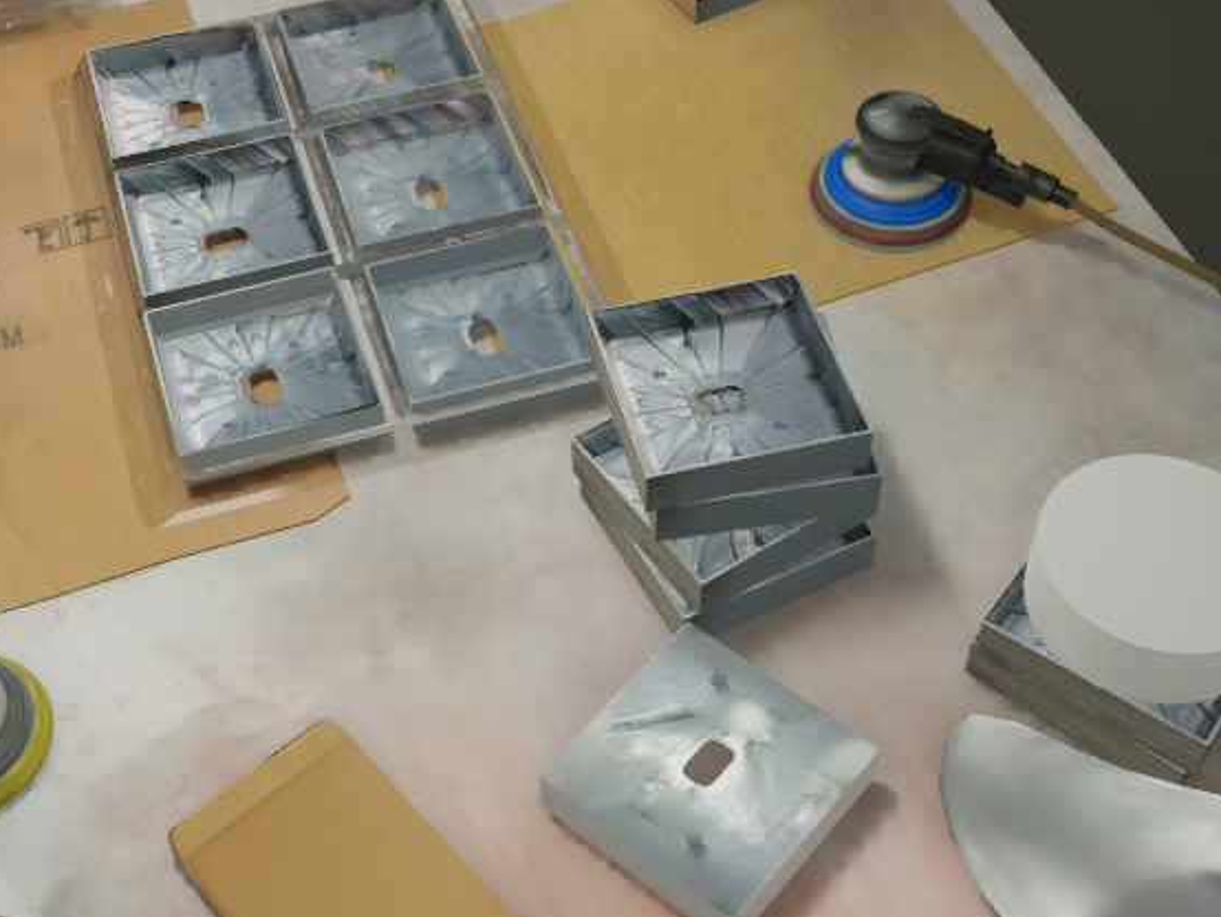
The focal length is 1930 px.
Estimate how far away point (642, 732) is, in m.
1.059
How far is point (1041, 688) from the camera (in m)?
1.062
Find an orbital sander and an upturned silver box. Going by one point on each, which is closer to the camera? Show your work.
Orbital sander: at (906, 157), depth ≈ 132.6 cm
Upturned silver box: at (660, 708), depth ≈ 106.9 cm
Comparison: 106.9 < 132.6
Answer: upturned silver box
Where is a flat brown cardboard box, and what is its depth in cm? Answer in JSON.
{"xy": [296, 878], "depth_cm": 102.6}
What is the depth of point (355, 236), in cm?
132.3
